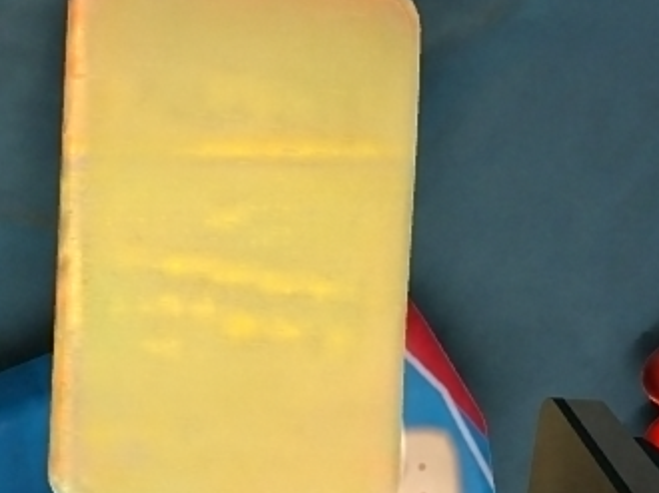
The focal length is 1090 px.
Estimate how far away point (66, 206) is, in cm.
21.3
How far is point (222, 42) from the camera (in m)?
0.208
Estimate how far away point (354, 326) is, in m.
0.215
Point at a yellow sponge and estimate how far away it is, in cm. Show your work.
Location: (208, 356)
Endpoints: (58, 240), (408, 258)
Apparent size = sqrt((408 - 58)^2 + (258 - 240)^2) = 350 px
Real size ≈ 6.9 cm
Depth = focal length * real size / apparent size = 1090 * 6.9 / 350 = 21.5 cm
